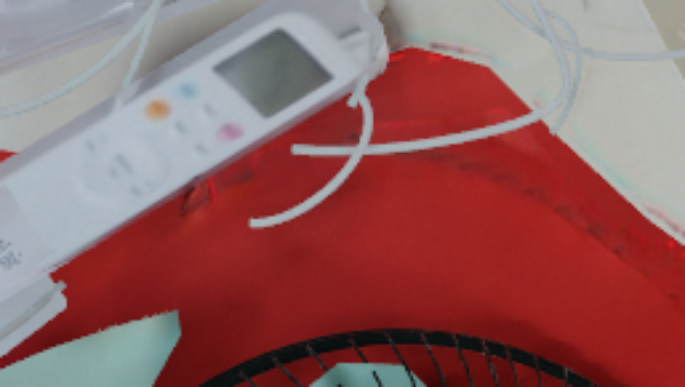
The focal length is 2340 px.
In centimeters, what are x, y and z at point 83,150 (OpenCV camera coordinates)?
(-8.8, -1.5, 80.0)

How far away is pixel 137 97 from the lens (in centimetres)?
80.3

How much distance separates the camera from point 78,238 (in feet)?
2.632

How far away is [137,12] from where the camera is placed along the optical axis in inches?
32.66

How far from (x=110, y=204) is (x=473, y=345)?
13.2 centimetres

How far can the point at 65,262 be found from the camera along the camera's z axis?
809 mm

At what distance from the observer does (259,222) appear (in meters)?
0.814

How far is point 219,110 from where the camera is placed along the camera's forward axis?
0.804 metres

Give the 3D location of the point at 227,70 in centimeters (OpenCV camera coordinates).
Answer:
(-3.9, -4.2, 80.6)

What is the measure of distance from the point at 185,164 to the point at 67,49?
0.248 feet

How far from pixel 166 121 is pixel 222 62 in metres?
0.028

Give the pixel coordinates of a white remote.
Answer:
[262, 57]

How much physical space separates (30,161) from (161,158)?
44 millimetres

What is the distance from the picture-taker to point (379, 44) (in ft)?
2.663

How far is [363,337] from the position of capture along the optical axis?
786 millimetres
